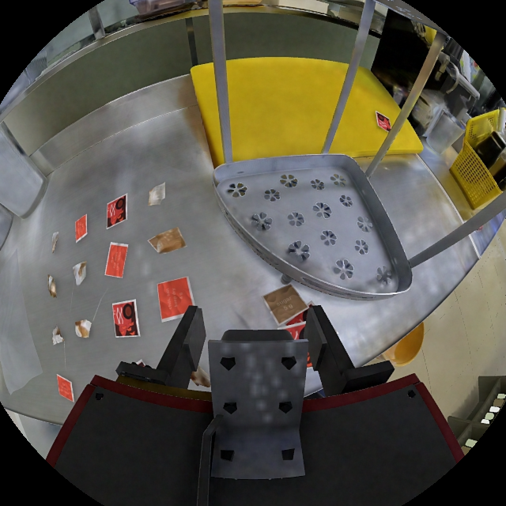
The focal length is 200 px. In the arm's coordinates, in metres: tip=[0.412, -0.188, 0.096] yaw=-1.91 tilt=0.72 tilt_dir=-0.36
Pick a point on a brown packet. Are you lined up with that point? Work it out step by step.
Brown packet: pixel (288, 303)
Where the gripper would land, going straight down: (252, 325)
Error right in the image ~ 0.046 m
Error up in the image ~ 0.027 m
Image right, in the arm's axes = (cos(yaw), sin(yaw)) = (cos(-1.91), sin(-1.91)) = (-0.333, -0.943)
Image up, in the arm's axes = (-sin(yaw), cos(yaw)) = (0.943, -0.333)
Move = error right * image right + error up * image up = 0.046 * (-0.333, -0.943) + 0.027 * (0.943, -0.333) = (0.010, -0.052) m
Target = tip + move = (0.412, -0.188) + (0.010, -0.052) = (0.422, -0.240) m
Length of the move = sqrt(0.010**2 + (-0.052)**2) = 0.053 m
Lined up (within 0.02 m)? 0.053 >= 0.02, so no
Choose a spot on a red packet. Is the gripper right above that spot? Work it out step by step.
Red packet: pixel (115, 249)
Where the gripper would land, going straight down: (252, 325)
Error right in the image ~ -0.223 m
Error up in the image ~ 0.104 m
Image right, in the arm's axes = (cos(yaw), sin(yaw)) = (cos(-1.91), sin(-1.91)) = (-0.333, -0.943)
Image up, in the arm's axes = (-sin(yaw), cos(yaw)) = (0.943, -0.333)
Move = error right * image right + error up * image up = -0.223 * (-0.333, -0.943) + 0.104 * (0.943, -0.333) = (0.172, 0.176) m
Target = tip + move = (0.412, -0.188) + (0.172, 0.176) = (0.584, -0.012) m
Length of the move = sqrt(0.172**2 + 0.176**2) = 0.246 m
Lined up (within 0.02 m)? 0.246 >= 0.02, so no
